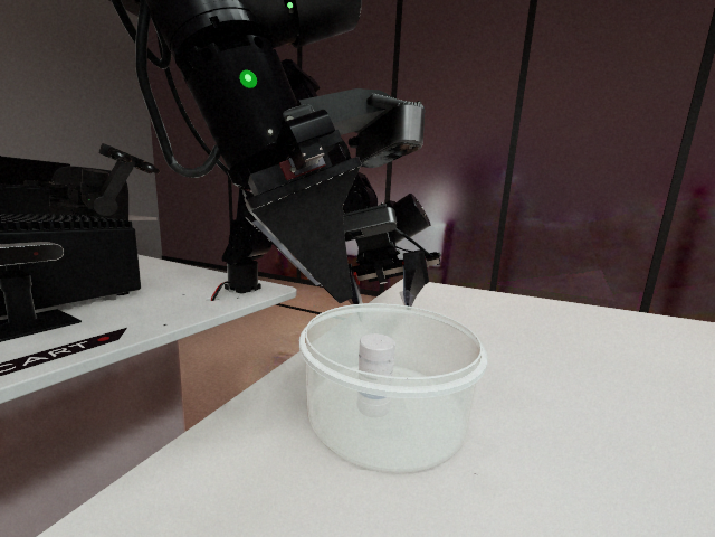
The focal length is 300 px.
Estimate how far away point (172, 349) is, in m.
0.590
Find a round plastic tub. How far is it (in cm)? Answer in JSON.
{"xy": [380, 415], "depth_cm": 19.7}
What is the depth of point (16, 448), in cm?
41.2
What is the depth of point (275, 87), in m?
0.168
